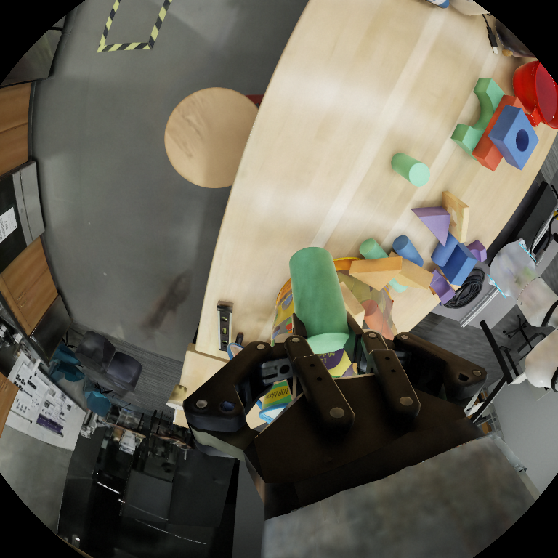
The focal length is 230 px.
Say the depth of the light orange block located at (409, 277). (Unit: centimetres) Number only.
40.8
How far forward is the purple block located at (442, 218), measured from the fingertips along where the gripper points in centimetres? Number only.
21.3
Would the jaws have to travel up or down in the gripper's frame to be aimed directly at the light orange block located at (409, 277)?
down
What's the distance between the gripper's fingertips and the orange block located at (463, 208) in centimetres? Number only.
34.7
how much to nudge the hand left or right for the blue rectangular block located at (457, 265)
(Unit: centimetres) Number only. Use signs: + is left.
-34.6
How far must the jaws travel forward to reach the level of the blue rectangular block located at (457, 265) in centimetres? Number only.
22.6
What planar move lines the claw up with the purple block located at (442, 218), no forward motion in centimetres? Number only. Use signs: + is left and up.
(-27.9, 9.2)
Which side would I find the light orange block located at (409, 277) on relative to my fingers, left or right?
right
